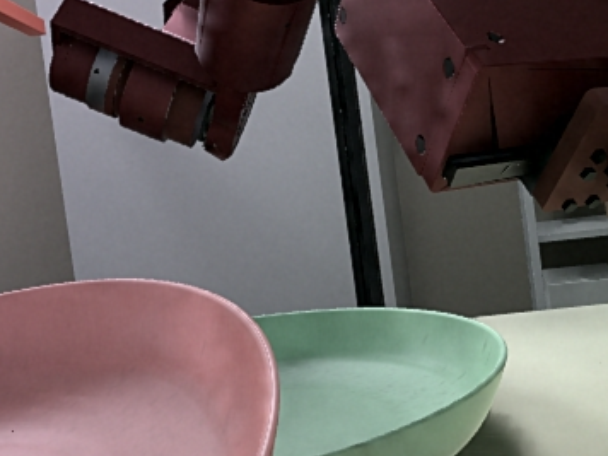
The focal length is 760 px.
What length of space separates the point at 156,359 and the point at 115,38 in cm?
37.8

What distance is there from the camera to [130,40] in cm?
52.9

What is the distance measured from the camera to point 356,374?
0.32m

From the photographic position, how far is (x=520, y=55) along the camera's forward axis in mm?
174

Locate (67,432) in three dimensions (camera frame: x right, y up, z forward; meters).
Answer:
(-0.056, -0.049, 0.192)

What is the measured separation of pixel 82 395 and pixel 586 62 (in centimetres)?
15.1

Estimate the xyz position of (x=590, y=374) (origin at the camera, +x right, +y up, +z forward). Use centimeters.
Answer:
(11.3, -5.8, 29.5)

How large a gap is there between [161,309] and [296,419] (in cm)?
10.1

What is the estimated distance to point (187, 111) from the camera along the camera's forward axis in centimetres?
54.7

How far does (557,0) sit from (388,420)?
0.15 metres

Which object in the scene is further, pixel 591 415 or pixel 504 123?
pixel 591 415

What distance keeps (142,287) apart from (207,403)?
4.3 centimetres

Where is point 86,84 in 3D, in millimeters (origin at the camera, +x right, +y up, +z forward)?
(-153, 102, 550)

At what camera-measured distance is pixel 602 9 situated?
0.20m

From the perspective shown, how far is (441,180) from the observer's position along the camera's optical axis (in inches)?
7.76

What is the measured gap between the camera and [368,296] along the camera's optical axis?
1244mm

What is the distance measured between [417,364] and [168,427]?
0.15 m

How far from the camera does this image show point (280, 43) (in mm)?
444

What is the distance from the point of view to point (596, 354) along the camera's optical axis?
32.1 centimetres
